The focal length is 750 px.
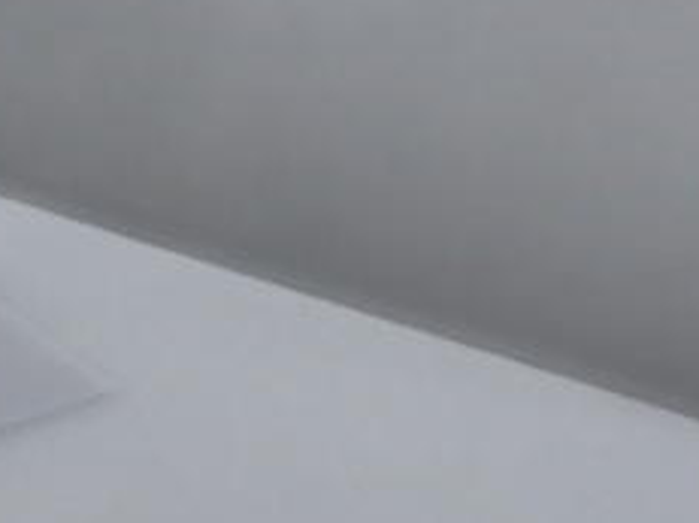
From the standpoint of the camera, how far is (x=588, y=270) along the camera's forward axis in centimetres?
19.9

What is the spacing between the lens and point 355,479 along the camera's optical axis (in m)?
0.11

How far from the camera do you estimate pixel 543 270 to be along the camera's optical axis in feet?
0.66

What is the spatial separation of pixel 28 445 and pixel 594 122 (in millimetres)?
150

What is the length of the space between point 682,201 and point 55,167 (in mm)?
158

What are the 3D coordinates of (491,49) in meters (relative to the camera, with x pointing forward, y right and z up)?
(0.195, 0.029, 0.048)

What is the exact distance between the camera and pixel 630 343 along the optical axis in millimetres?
200

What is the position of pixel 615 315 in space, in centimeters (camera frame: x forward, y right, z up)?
(19.9, 5.9, -1.4)

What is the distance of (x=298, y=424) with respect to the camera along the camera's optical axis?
0.12 metres

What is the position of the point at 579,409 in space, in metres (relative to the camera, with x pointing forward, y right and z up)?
(0.180, 0.047, -0.033)

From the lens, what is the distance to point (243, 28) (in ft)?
0.66

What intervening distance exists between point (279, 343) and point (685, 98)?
0.10 metres

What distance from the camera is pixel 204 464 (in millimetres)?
101

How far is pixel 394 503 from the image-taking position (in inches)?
4.30

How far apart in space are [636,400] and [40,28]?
184 mm

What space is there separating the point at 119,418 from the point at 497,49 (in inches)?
5.15

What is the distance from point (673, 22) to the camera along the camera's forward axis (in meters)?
0.19
